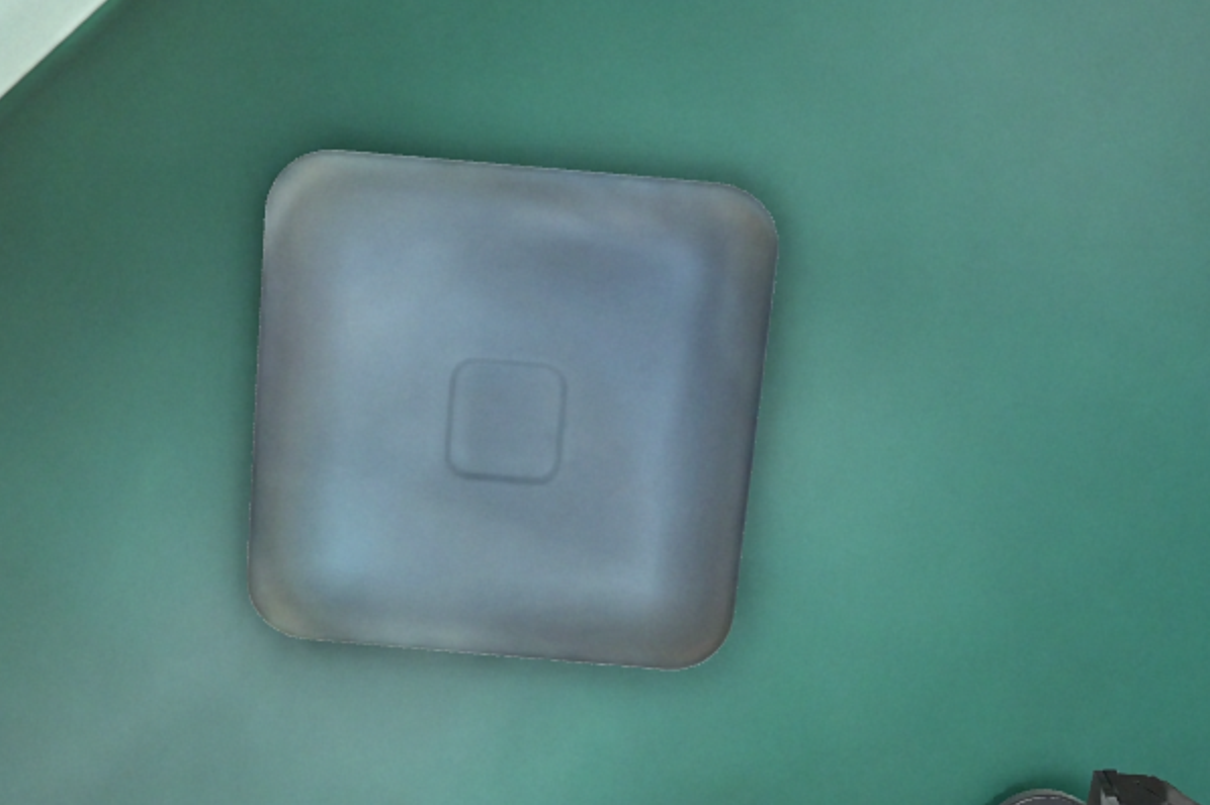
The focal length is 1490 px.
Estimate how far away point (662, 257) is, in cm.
21.4
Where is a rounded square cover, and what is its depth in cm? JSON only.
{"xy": [581, 466], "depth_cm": 22.0}
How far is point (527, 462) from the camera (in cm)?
22.1
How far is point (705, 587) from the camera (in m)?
0.22
